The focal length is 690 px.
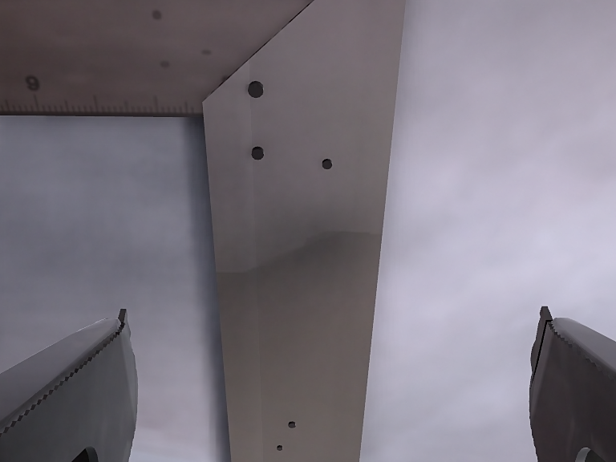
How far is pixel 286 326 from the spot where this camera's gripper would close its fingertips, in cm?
4.8

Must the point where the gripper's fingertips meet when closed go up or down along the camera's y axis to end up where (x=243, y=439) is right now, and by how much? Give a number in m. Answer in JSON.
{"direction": "down", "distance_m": 0.033}

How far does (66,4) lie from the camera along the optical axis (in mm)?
105

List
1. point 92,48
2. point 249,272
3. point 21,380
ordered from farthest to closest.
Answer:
1. point 249,272
2. point 92,48
3. point 21,380

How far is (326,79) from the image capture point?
11.2cm

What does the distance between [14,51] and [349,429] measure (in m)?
0.110

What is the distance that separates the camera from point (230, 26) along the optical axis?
0.353 ft

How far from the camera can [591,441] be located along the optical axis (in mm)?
76

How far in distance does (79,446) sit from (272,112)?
6.2 centimetres

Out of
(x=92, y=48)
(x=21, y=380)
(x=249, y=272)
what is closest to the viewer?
(x=21, y=380)

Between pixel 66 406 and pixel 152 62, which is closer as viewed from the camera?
pixel 66 406

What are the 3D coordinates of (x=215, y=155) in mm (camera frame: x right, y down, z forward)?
(-16, -13, 121)

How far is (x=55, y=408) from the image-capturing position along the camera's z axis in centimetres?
7.0

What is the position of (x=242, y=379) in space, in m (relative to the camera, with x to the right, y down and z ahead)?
(-0.015, 0.034, 0.155)

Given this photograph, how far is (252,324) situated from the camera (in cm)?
14.5

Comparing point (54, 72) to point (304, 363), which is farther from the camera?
point (304, 363)

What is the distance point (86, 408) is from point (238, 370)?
76 mm

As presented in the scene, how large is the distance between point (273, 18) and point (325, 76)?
0.012 m

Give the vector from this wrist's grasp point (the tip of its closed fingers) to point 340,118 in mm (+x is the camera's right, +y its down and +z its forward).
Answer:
(2, -37, 18)

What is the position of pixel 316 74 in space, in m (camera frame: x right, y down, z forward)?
(0.001, -0.025, 0.112)

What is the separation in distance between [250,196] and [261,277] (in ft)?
0.063

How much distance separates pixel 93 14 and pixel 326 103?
0.039 m

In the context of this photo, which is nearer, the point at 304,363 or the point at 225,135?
the point at 225,135

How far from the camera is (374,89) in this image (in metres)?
0.113

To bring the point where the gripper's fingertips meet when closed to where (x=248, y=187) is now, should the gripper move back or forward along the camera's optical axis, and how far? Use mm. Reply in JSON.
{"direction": "forward", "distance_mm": 26}

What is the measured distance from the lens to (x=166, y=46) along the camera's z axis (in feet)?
0.360

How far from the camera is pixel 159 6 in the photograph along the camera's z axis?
0.106 metres
